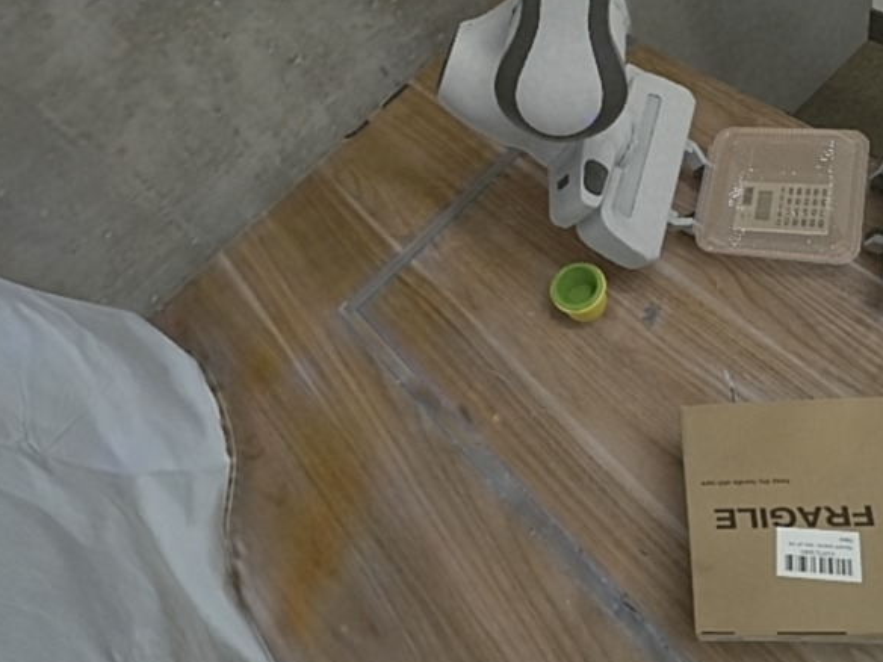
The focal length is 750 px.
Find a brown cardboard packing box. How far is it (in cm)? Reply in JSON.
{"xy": [824, 501], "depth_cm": 52.0}
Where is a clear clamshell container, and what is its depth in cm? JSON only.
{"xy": [786, 210], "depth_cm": 65.8}
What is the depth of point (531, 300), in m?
0.79
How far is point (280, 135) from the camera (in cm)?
95.6
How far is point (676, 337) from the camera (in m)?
0.71
